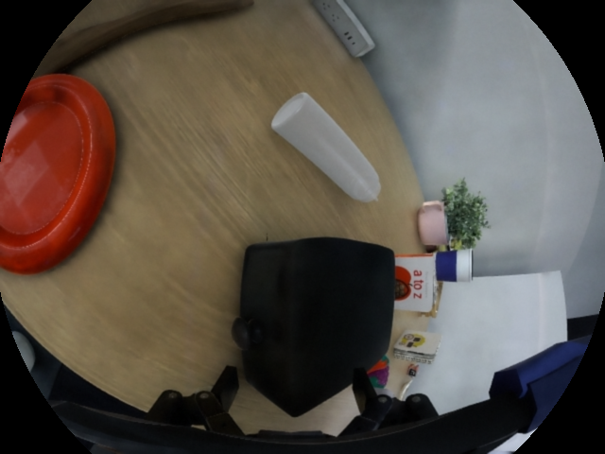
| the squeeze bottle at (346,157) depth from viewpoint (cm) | 21.7 |
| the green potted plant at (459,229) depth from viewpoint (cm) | 45.5 |
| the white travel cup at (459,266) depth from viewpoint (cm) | 41.3 |
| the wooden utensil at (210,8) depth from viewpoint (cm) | 13.5 |
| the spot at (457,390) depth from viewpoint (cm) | 42.1 |
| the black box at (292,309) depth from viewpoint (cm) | 12.2 |
